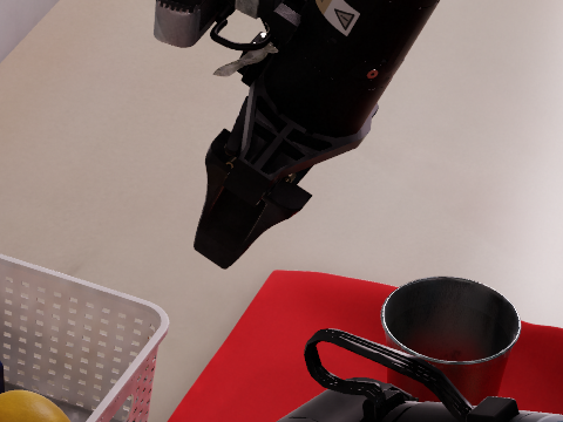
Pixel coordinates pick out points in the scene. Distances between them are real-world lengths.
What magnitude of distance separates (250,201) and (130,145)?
0.45 meters

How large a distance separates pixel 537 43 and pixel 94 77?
0.31 meters

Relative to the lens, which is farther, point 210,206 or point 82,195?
point 82,195

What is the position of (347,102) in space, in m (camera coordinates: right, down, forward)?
(0.033, -0.054, 1.465)

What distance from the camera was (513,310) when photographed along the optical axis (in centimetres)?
163.4

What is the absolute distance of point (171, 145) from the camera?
1.89 m

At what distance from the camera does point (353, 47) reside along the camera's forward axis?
56.80 inches

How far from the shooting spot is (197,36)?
1.46 meters

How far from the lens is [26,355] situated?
1.66 m

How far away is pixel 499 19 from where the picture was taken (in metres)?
2.04

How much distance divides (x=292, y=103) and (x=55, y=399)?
0.29m

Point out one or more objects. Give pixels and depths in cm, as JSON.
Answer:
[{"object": "white plastic basket", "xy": [130, 376], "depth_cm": 155.8}]

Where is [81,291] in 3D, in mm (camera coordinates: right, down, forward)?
(-110, 44, 1621)

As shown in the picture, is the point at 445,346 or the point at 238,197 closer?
the point at 238,197

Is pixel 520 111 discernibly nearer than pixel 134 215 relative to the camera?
No

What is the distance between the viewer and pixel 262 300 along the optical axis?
5.685 ft

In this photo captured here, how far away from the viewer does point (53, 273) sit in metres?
1.62

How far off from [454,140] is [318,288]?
21.5 centimetres
